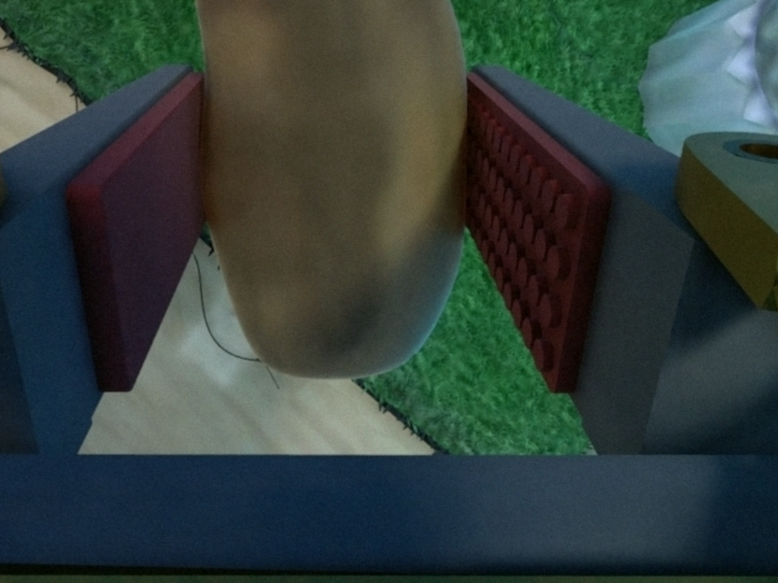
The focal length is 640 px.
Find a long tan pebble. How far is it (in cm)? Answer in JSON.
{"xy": [336, 197], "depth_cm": 8.6}
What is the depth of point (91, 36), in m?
0.26
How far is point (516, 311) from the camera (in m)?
0.07
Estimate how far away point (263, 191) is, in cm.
8.7
